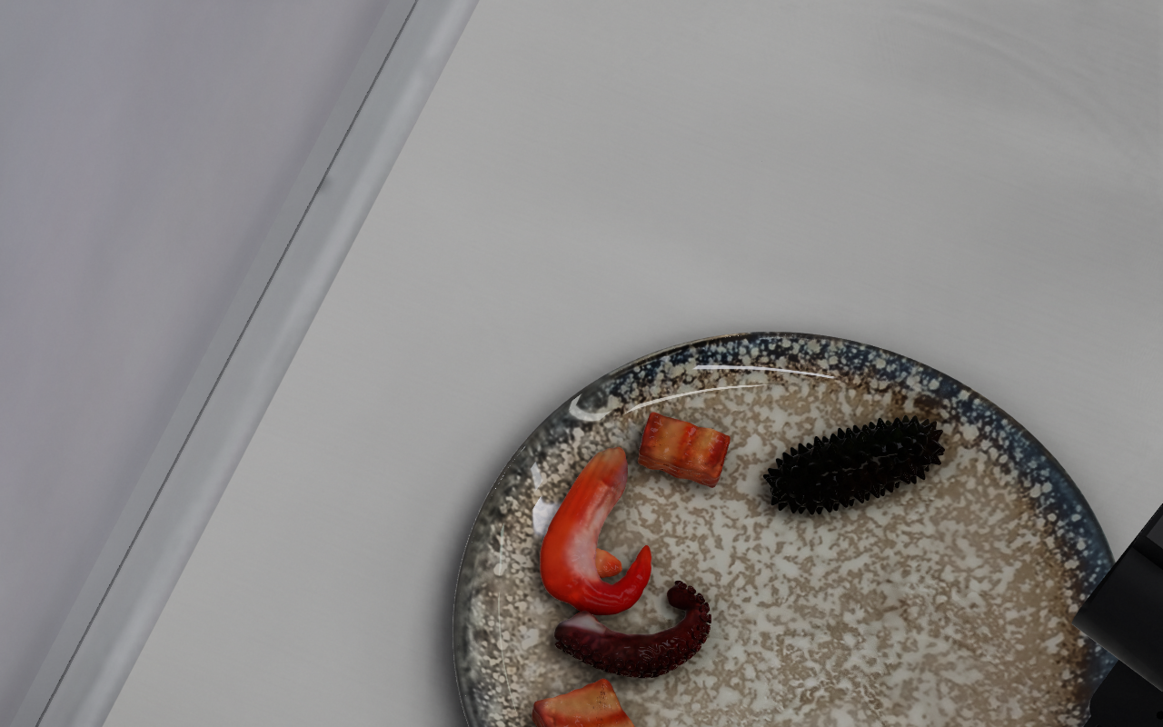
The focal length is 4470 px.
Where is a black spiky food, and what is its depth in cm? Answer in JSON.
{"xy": [838, 469], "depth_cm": 184.5}
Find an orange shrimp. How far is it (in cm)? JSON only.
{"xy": [573, 532], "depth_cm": 183.4}
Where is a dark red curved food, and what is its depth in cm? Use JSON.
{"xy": [690, 631], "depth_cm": 181.7}
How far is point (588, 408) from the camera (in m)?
1.866
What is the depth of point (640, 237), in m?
1.932
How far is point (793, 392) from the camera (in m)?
1.879
